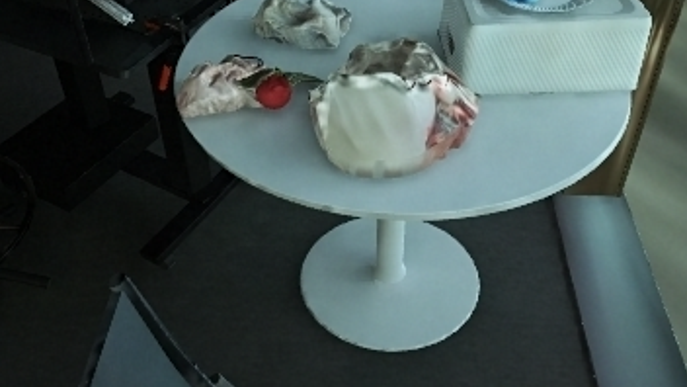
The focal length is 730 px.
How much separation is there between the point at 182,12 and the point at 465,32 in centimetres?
75.4

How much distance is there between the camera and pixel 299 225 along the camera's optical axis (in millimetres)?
2347

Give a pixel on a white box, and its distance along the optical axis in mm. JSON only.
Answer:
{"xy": [592, 40], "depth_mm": 1488}

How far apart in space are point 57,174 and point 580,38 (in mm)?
1559

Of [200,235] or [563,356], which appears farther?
[200,235]

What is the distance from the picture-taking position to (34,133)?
7.790 feet

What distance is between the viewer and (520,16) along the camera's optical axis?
1.493 metres

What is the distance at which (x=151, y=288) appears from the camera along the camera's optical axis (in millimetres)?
2157

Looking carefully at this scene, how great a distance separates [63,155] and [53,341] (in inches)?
23.87

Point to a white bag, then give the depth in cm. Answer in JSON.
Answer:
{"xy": [362, 128], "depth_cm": 133.2}

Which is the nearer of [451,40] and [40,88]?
[451,40]

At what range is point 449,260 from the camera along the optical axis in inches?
86.90

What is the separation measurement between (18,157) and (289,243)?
907 mm

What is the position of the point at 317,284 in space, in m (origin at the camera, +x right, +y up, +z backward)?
(-0.078, -0.266, -2.145)

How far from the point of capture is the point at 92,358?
799mm

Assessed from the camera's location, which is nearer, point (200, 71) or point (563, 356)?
point (200, 71)

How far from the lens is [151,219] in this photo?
7.793 feet

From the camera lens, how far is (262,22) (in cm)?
176.1

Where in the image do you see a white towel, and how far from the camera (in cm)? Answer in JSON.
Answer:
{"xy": [295, 14], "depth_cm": 172.5}

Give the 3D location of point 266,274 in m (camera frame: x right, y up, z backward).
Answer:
(-0.232, -0.243, -2.193)
